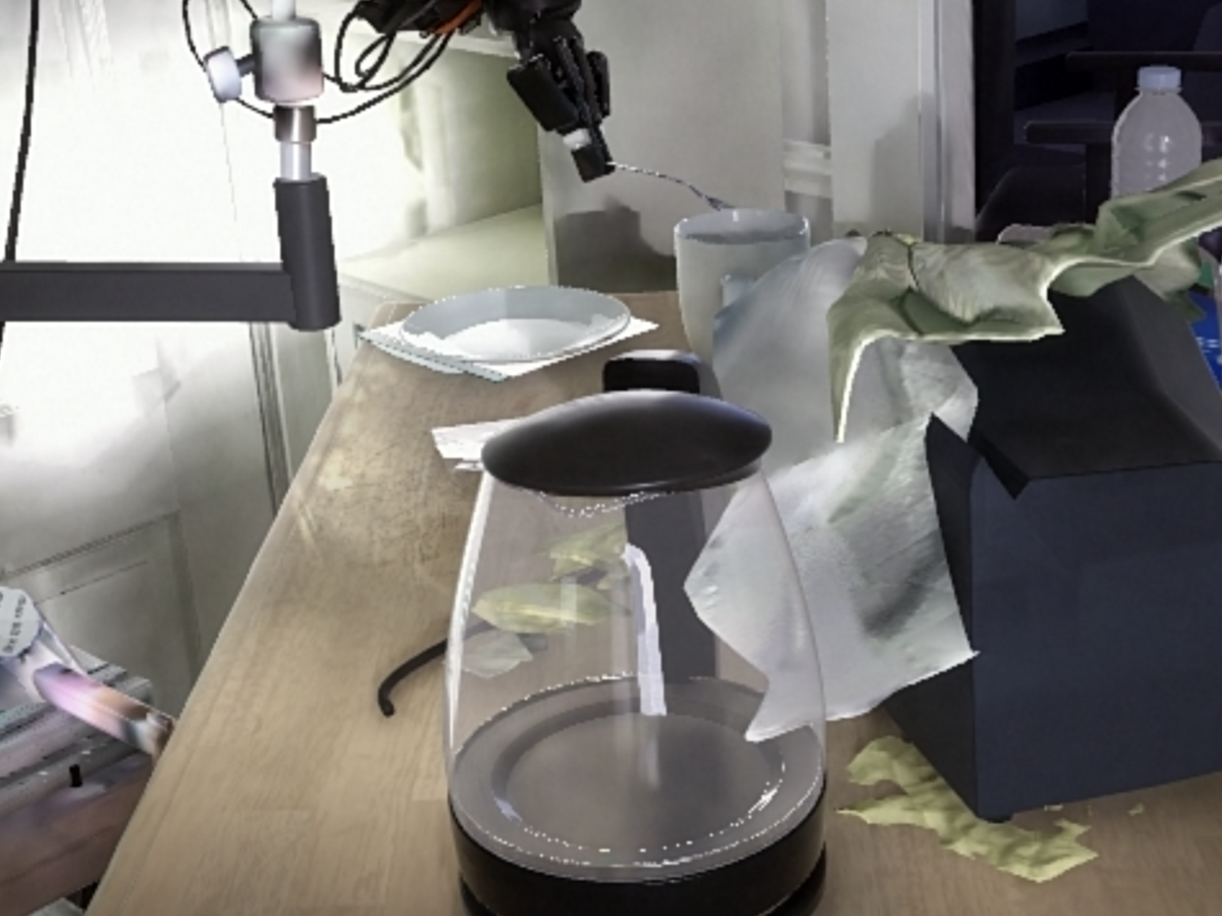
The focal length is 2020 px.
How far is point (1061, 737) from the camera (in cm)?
85.0
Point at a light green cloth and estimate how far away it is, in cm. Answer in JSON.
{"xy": [893, 762], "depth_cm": 92.7}
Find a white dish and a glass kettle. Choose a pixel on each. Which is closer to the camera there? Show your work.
White dish: pixel (549, 325), depth ≈ 153.9 cm
Glass kettle: pixel (572, 806), depth ≈ 75.1 cm
Depths: 75.1 < 153.9
Closer: glass kettle
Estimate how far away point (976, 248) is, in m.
0.807
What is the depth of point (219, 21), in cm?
206.6
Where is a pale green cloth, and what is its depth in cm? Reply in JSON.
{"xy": [937, 276], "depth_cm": 82.2}
